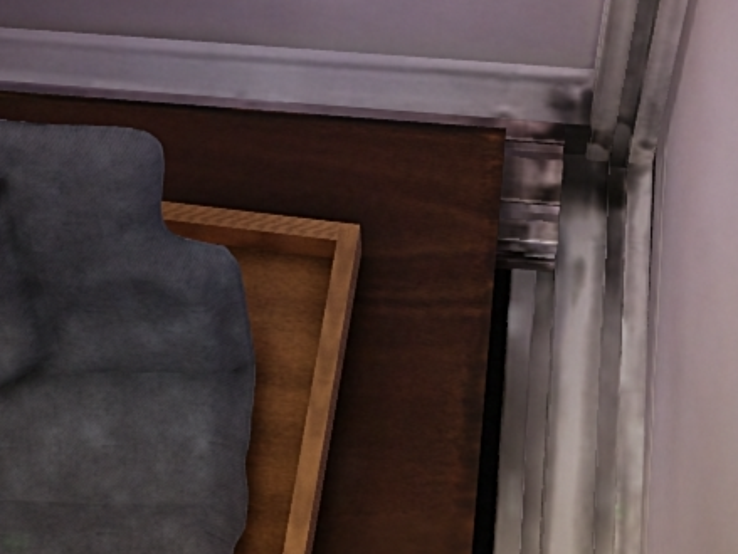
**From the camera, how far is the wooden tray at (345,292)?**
approx. 80 centimeters

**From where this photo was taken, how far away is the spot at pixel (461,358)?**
approx. 82 centimeters

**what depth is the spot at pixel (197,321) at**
approx. 75 centimeters

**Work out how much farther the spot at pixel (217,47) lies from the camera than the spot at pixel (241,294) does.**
approx. 15 centimeters

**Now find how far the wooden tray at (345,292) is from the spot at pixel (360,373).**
approx. 4 centimeters

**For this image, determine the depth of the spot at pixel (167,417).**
approx. 77 centimeters

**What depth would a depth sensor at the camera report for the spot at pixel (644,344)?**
approx. 86 centimeters

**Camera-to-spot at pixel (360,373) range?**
approx. 82 centimeters

